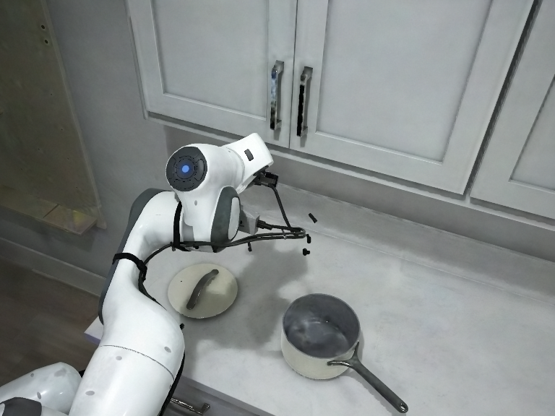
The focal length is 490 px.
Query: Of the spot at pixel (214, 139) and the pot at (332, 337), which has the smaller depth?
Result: The pot at (332, 337)
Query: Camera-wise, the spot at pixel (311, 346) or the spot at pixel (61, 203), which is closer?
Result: The spot at pixel (311, 346)
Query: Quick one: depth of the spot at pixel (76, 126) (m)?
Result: 1.82 meters
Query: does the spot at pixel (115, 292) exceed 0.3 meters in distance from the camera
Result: Yep
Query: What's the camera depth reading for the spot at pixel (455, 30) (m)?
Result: 0.82 meters
